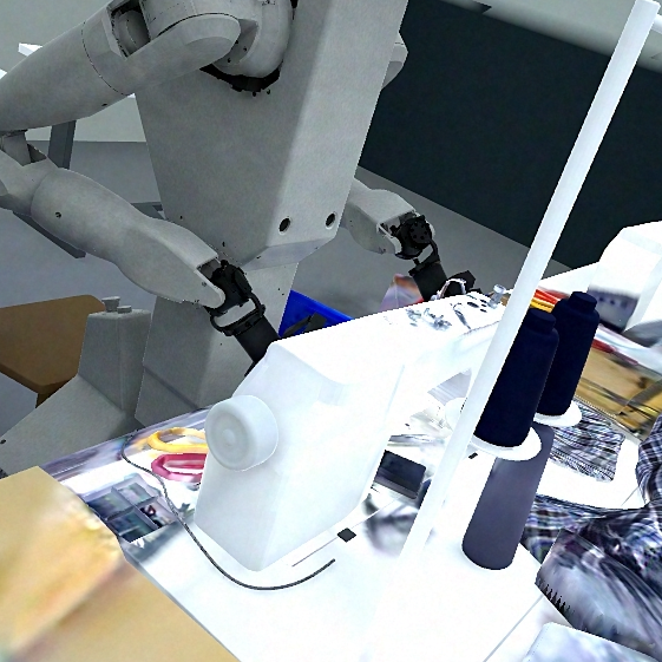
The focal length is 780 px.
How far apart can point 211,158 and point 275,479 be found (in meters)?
0.59

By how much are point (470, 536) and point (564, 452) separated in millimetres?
409

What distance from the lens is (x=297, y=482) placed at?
2.972 feet

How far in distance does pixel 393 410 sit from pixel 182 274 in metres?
0.38

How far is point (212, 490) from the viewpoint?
949 millimetres

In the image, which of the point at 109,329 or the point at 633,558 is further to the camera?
the point at 109,329

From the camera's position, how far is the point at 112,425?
1.58 m

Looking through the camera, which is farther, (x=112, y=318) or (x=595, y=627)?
(x=112, y=318)

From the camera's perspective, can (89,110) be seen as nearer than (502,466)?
No

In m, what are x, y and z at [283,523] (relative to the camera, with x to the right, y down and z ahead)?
(-0.056, 0.228, 0.927)

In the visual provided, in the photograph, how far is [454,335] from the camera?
3.664ft

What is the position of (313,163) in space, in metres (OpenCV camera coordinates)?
(-0.027, -0.258, 1.203)

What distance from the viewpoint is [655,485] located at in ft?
4.35

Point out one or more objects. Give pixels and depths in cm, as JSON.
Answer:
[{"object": "scissors", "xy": [183, 454], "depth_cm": 108.2}, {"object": "handwheel", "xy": [238, 437], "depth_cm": 84.9}]

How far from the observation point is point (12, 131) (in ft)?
3.88

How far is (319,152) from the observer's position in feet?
3.94

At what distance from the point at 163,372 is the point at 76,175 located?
1.290 ft

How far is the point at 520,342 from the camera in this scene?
0.66m
